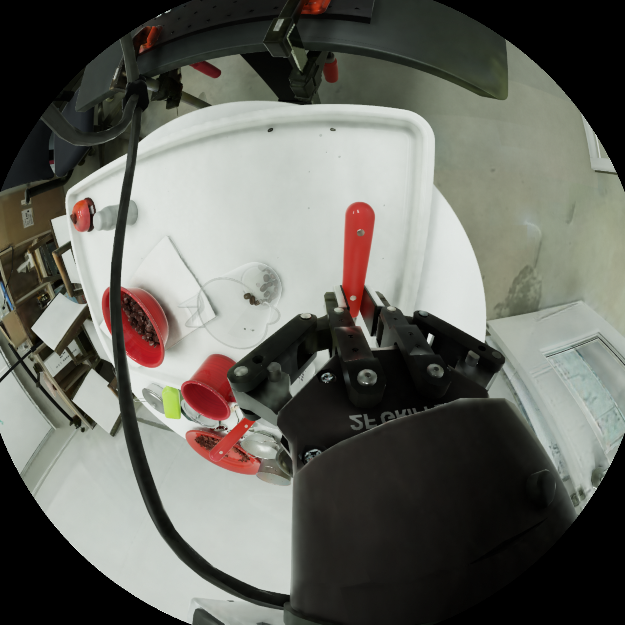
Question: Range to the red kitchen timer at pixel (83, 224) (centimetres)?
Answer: 25.5 cm

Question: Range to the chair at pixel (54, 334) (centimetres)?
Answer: 65.2 cm

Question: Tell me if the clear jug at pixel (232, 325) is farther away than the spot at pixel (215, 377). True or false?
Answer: false

